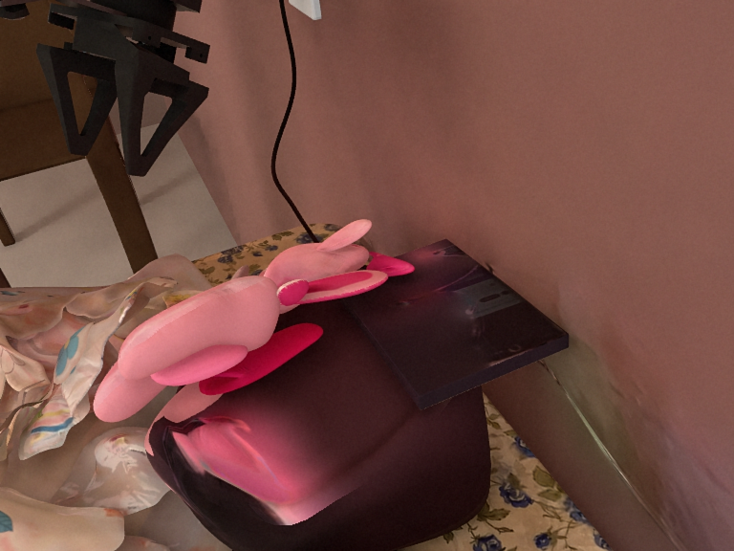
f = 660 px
Prompt: What distance separates the pink plush toy located at 218,341 from the camera? Tell me briefly.
Response: The z-distance from the camera to the pink plush toy located at 218,341 is 41.5 cm.

Prompt: What distance separates the dark rectangular slab located at 448,296 from the camera? Tell me briefly.
Response: The z-distance from the camera to the dark rectangular slab located at 448,296 is 50.0 cm.

Prompt: What distance separates the black power cord located at 285,194 from the camera? Tell me briefly.
Response: The z-distance from the camera to the black power cord located at 285,194 is 70.8 cm.

Prompt: What distance separates the surface at 190,451 from the camera? Tell me briefly.
Response: The z-distance from the camera to the surface at 190,451 is 42.4 cm.

